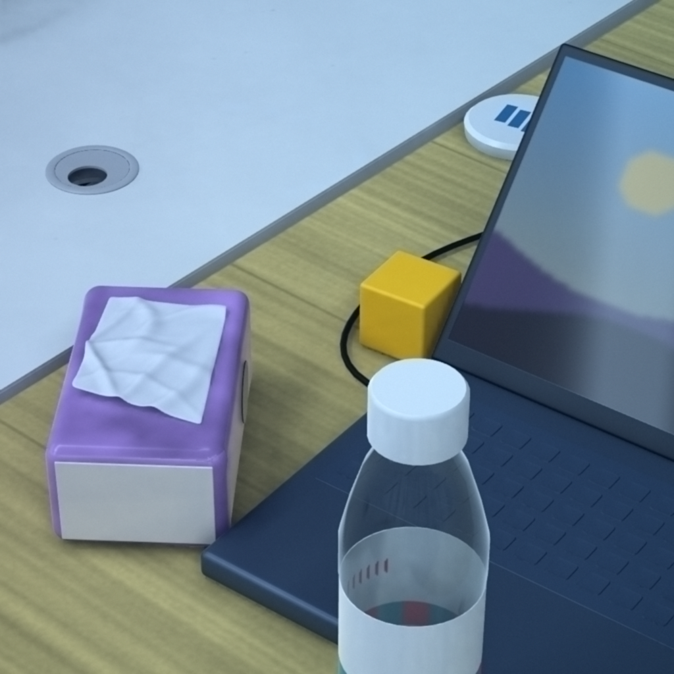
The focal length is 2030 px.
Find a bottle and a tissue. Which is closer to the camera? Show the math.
Bottle: at (422, 532), depth ≈ 78.4 cm
Tissue: at (178, 349), depth ≈ 105.5 cm
Compare the depths: 78.4 < 105.5
Closer: bottle
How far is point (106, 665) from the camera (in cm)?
96.5
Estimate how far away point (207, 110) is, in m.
1.393
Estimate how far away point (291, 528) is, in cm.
102.0
